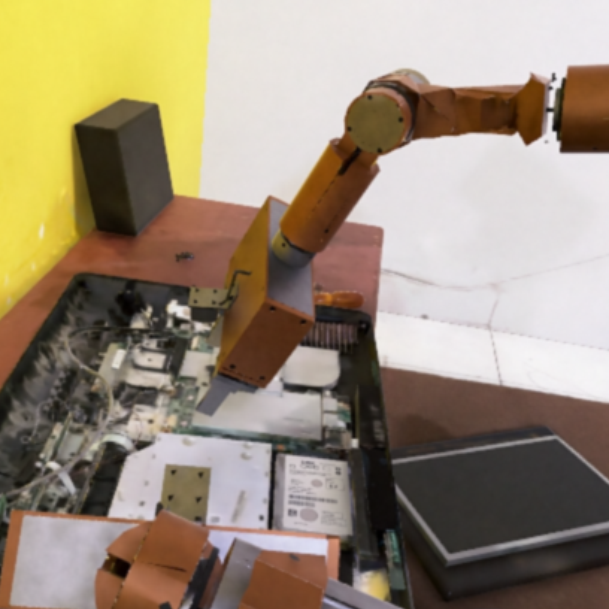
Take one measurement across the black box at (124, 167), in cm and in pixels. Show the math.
True size ≈ 21.7 cm
Edges: (114, 103), (136, 235)
Size in the image = √((136 − 114)² + (235 − 103)²) = 134 px
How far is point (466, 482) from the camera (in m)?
1.412
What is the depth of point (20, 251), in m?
0.966
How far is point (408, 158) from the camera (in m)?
1.822
